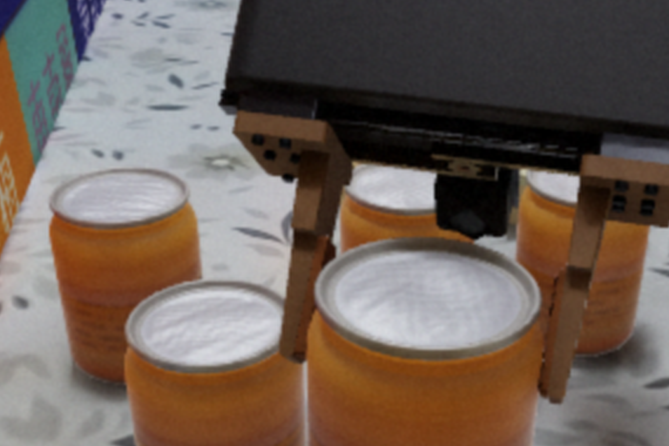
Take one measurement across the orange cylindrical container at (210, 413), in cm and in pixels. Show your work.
True size ≈ 6.3 cm
Edges: (133, 425), (305, 399)
Apparent size = √((305 - 133)² + (425 - 399)²) = 174 px
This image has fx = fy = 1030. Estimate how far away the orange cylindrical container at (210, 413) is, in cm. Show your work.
Distance from the camera = focal length · true size / apparent size = 1030 · 6.3 / 174 = 37.3 cm
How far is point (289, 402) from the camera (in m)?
0.384
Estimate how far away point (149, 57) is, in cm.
92.3
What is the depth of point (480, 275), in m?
0.291
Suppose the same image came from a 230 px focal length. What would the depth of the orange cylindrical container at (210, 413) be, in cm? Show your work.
Distance from the camera = focal length · true size / apparent size = 230 · 6.3 / 174 = 8.3 cm
